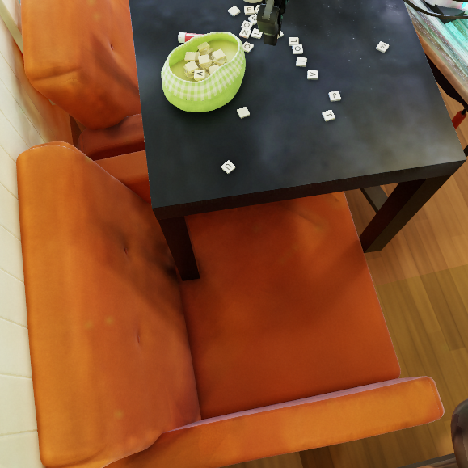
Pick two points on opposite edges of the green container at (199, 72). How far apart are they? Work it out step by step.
True size ≈ 15.4 cm
Opposite edges: (161, 78), (245, 66)
Size in pixels = √((245 - 161)² + (78 - 66)²) = 85 px
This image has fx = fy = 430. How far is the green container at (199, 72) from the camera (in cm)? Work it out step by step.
Depth = focal length × true size / size in pixels = 430 × 15.4 / 85 = 77.9 cm
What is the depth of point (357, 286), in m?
1.139
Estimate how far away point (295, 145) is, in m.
0.761
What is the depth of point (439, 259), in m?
1.625
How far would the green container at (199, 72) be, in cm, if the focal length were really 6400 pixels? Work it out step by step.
Depth = focal length × true size / size in pixels = 6400 × 15.4 / 85 = 1159.5 cm
